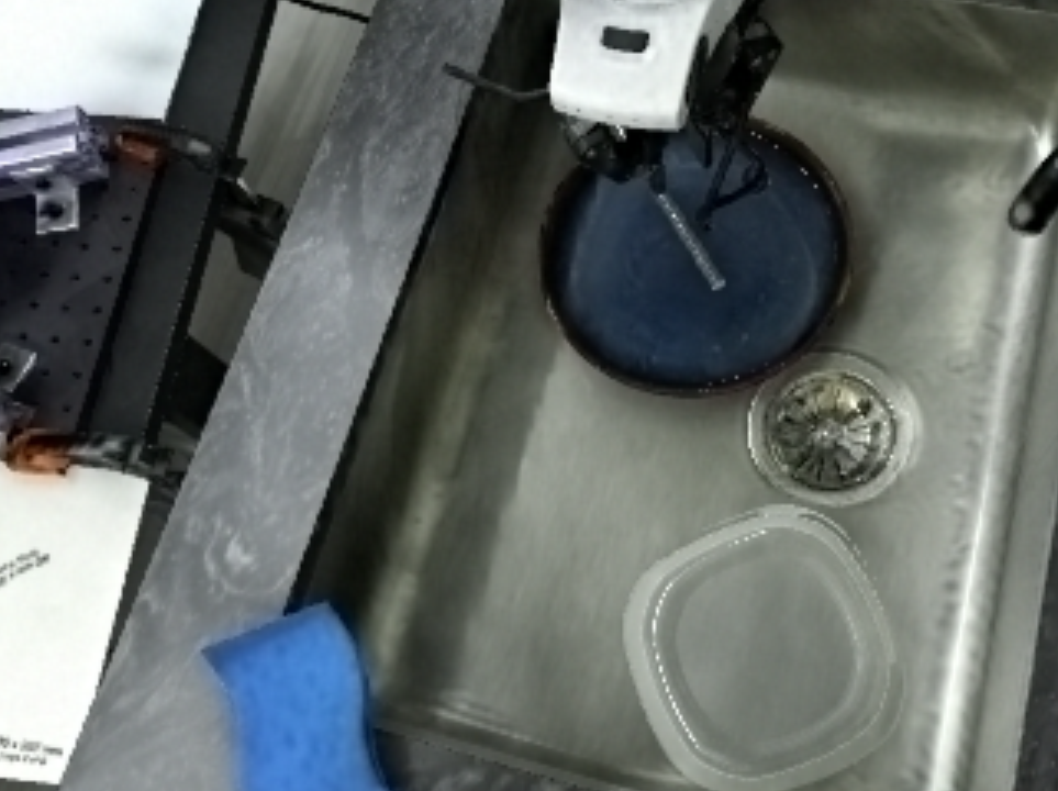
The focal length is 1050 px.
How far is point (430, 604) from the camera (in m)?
0.696
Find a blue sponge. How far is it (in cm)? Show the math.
Location: (321, 687)
Edges: (238, 757), (372, 720)
Apparent span = √((372 - 238)² + (757 - 720)²) = 139 px
Physical span ≈ 6.8 cm
Distance from the camera = focal length · physical span / apparent span = 1050 · 6.8 / 139 = 51.4 cm
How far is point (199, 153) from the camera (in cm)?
76.7
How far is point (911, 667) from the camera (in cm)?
65.6
